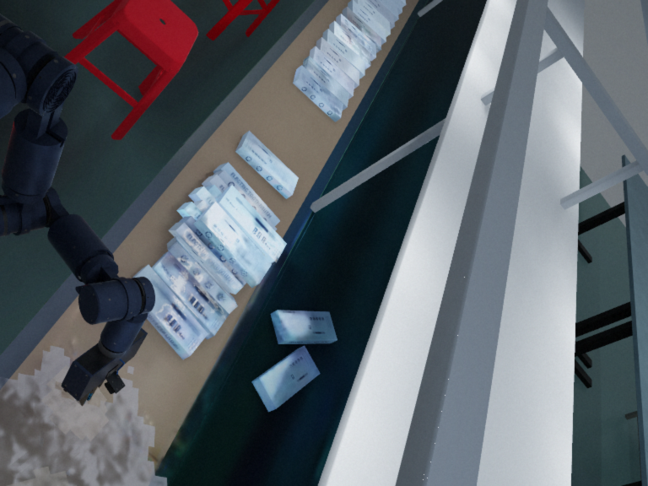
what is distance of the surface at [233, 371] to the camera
1.87 metres
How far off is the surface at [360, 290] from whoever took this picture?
2.44 metres
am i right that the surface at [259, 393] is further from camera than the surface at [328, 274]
No
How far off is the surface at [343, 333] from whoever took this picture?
2.27 metres
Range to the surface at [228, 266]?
1.90 metres
